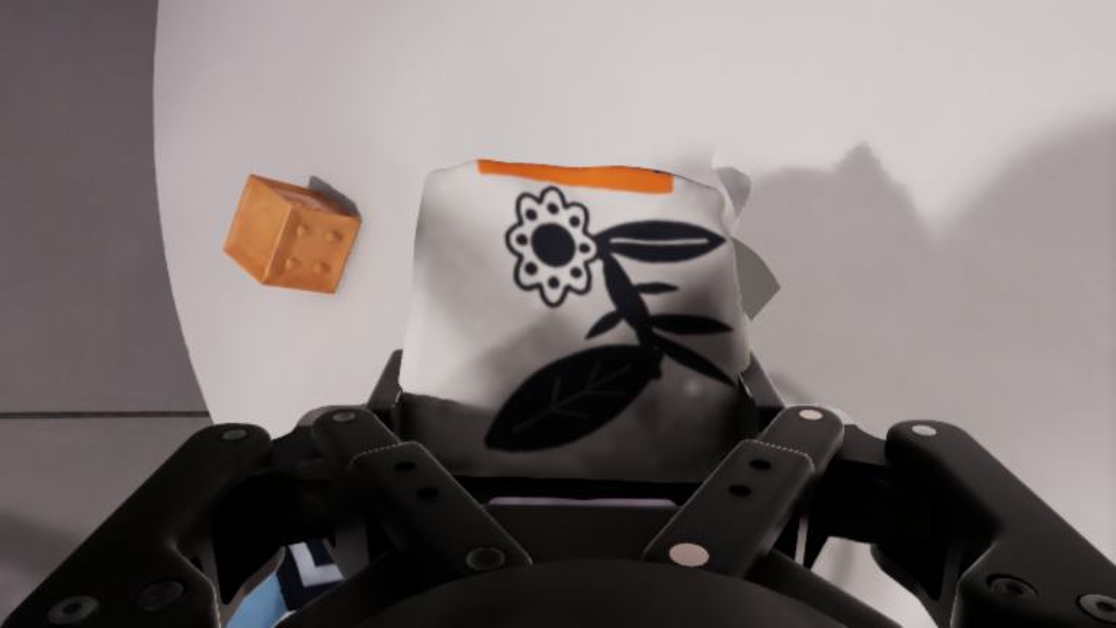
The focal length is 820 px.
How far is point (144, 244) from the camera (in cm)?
119.2
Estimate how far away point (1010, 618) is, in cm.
9.8
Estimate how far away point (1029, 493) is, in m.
0.124
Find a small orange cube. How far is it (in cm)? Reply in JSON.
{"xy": [276, 223], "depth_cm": 50.1}
